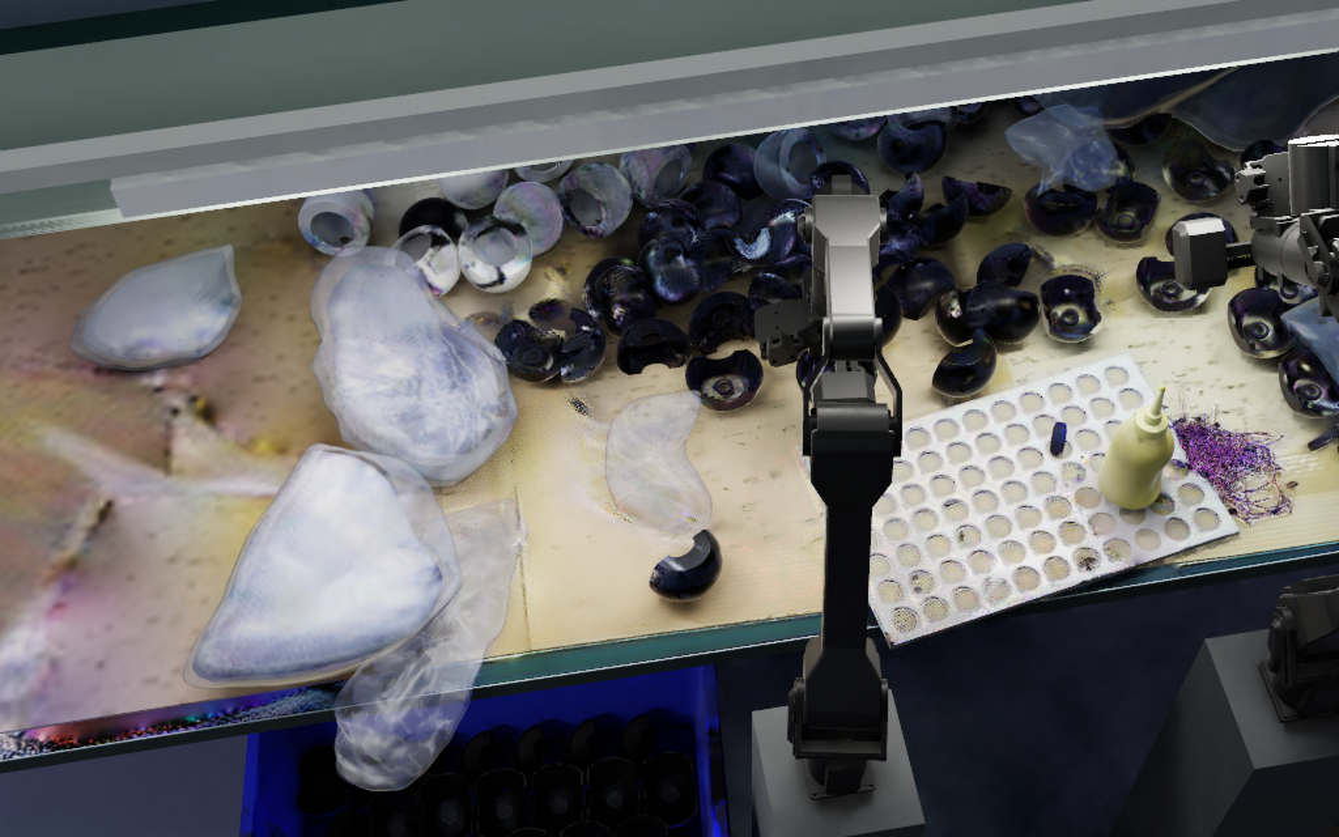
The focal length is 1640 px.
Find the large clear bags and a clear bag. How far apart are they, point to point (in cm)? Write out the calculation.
Large clear bags: at (321, 590), depth ≈ 159.6 cm
Clear bag: at (372, 751), depth ≈ 156.8 cm
Gap in the image plane ≈ 16.1 cm
Depth gap = 159.6 - 156.8 = 2.8 cm
Straight-line distance = sqrt(gap in the image plane^2 + depth gap^2) = sqrt(16.1^2 + 2.8^2) = 16.3 cm
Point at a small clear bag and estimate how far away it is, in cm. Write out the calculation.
Pixel: (649, 453)
Edge pixels: (648, 395), (663, 530)
Size in pixels = sqrt((663 - 648)^2 + (530 - 395)^2) = 136 px
True size ≈ 14.6 cm
Distance = focal length * true size / size in pixels = 1640 * 14.6 / 136 = 176.1 cm
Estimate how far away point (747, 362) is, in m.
1.822
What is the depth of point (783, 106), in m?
1.374
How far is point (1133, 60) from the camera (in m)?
1.393
